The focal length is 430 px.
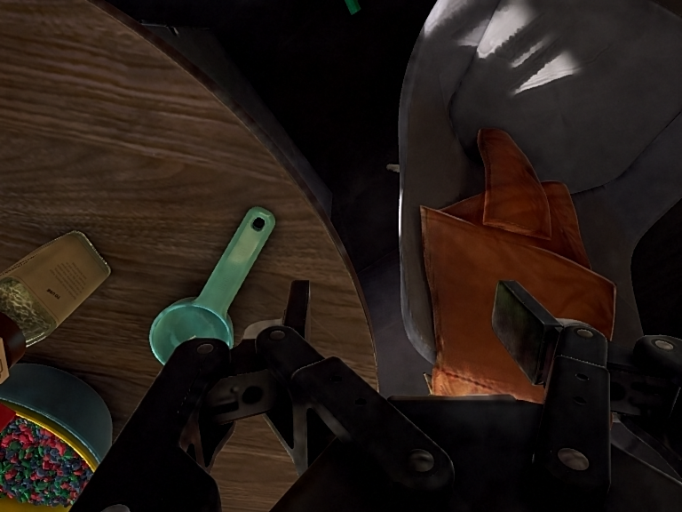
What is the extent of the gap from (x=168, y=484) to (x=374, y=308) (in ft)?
3.847

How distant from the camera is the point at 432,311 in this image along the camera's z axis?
0.716 meters

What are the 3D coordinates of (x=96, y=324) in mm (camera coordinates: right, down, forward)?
(-209, 59, 364)

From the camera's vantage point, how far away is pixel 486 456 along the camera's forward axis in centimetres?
8.1

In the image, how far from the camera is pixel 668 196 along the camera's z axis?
0.957 meters

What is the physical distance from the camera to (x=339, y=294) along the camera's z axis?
0.347 metres

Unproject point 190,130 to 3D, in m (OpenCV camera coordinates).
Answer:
(-0.102, -0.085, 0.289)

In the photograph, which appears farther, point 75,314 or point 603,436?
point 75,314

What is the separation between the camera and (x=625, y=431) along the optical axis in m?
1.152

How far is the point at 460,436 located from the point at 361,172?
4.258 ft

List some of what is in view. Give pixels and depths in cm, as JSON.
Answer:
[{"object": "blue bowl", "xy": [30, 382], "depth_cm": 34.2}, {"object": "colored pebbles", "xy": [22, 445], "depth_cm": 39.0}, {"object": "teal measuring scoop", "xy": [244, 251], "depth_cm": 31.5}, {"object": "yellow bowl", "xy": [17, 408], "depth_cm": 31.1}, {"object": "bottle", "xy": [57, 268], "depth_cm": 29.0}]

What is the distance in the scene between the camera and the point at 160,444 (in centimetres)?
8.1

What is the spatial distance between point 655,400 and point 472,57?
0.889 metres

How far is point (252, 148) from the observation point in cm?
29.4

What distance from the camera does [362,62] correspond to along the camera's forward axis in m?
1.202

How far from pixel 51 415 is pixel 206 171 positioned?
219 millimetres

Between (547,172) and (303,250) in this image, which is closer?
(303,250)

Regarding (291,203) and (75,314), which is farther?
(75,314)
